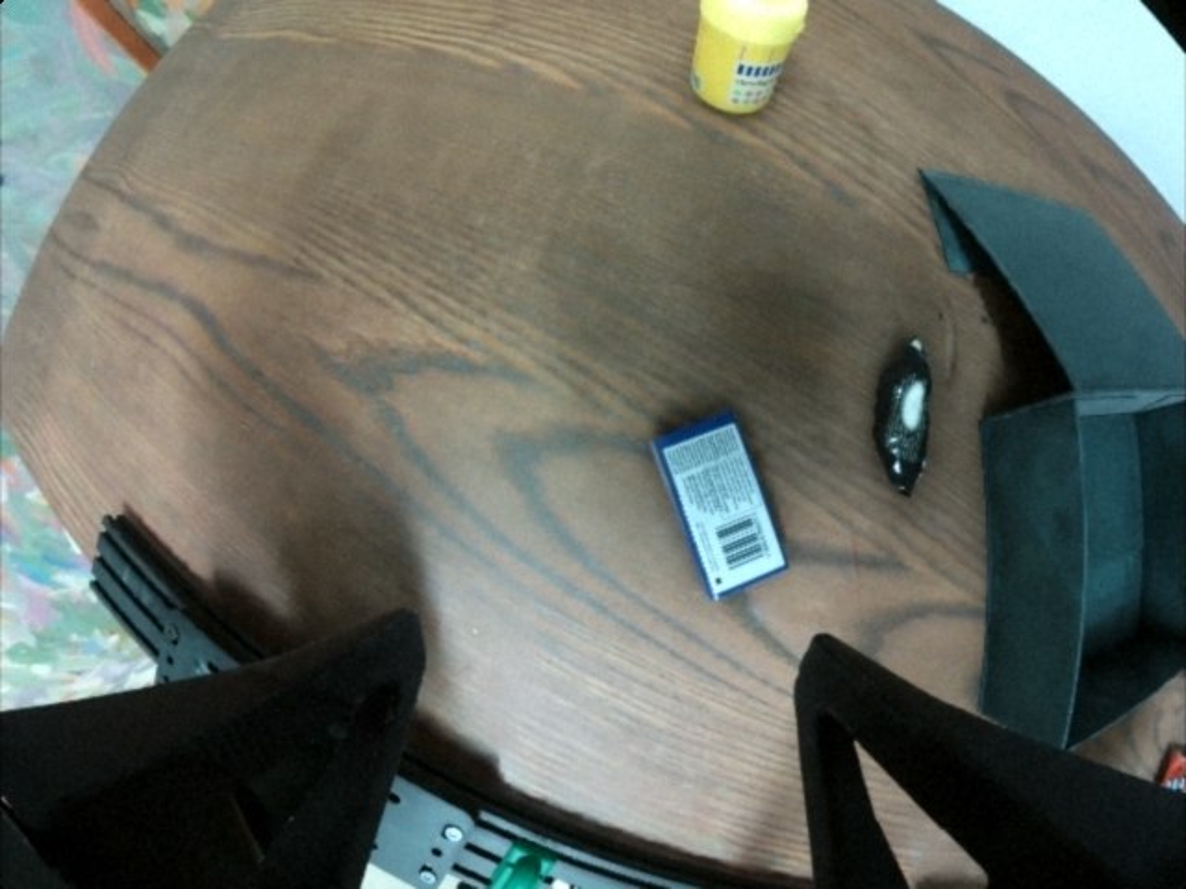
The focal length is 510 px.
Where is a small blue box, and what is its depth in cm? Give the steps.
Position in the image: (710, 489)
Endpoints: (691, 425), (749, 584)
Span in pixels = sqrt((749 - 691)^2 + (584 - 425)^2) = 169 px
Real span ≈ 7.5 cm
Distance = focal length * real span / span in pixels = 510 * 7.5 / 169 = 22.6 cm
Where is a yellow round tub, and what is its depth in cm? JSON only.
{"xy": [736, 63], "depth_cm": 21.5}
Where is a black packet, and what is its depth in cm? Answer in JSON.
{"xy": [899, 439], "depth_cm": 22.3}
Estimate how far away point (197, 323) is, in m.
0.26
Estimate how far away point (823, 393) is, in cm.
24.1
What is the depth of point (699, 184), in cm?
25.5
